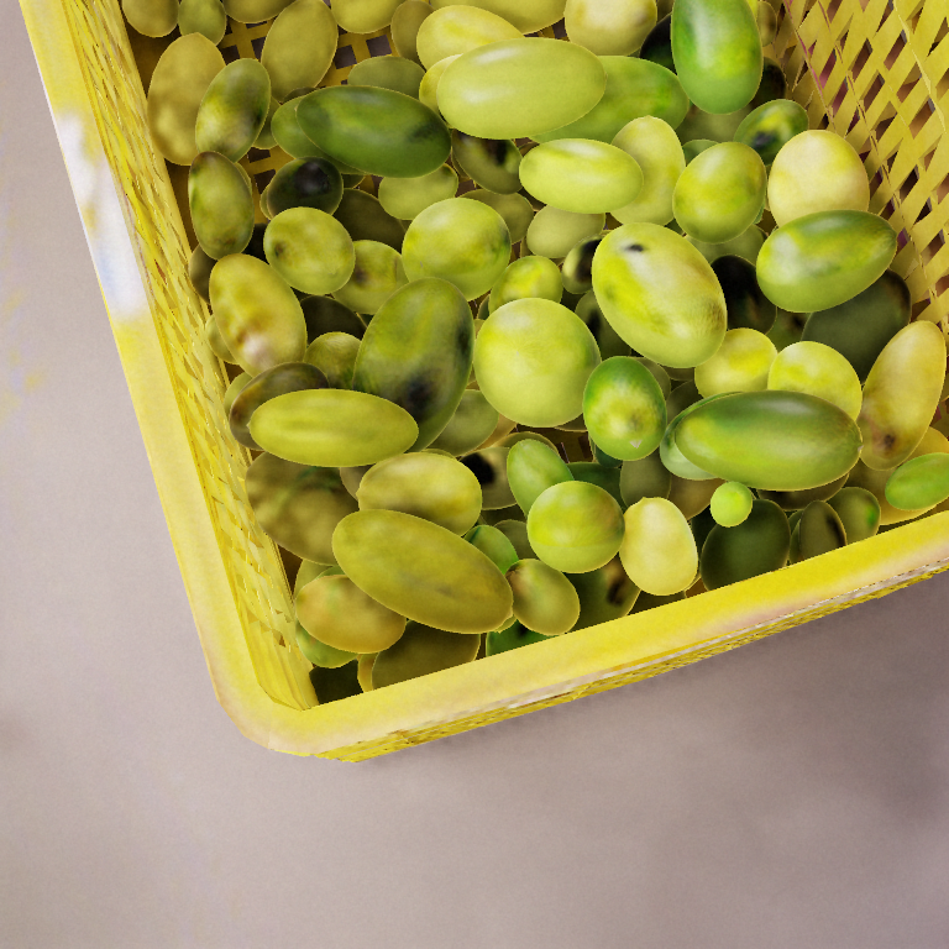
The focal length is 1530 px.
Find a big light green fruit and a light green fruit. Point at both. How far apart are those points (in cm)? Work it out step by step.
Big light green fruit: pixel (536, 367), depth ≈ 66.0 cm
Light green fruit: pixel (556, 78), depth ≈ 69.3 cm
Gap in the image plane ≈ 13.4 cm
Depth gap = 69.3 − 66.0 = 3.3 cm
Total distance = √(gap in the image plane² + depth gap²) = √(13.4² + 3.3²) = 13.8 cm
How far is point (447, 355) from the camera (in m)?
0.67
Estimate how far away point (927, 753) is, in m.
0.76
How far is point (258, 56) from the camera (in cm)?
84.4
